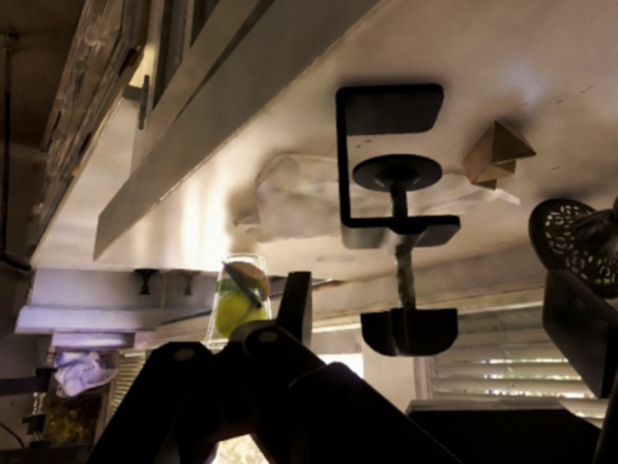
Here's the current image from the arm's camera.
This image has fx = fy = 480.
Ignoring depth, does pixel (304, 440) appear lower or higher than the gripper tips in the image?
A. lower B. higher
A.
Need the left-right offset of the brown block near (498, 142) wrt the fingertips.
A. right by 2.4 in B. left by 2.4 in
A.
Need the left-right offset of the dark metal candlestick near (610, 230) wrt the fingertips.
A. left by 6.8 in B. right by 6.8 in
B.
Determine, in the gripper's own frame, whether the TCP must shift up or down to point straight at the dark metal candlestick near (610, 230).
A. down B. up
A.
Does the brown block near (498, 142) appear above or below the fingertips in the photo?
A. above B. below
A.
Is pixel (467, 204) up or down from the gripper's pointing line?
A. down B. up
A.
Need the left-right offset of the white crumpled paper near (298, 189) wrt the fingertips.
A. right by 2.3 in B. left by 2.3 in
B.
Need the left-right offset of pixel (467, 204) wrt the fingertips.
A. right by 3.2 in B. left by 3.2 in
A.
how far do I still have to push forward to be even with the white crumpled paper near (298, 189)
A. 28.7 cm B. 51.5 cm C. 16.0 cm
C.
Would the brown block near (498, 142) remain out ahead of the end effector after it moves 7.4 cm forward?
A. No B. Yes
B.
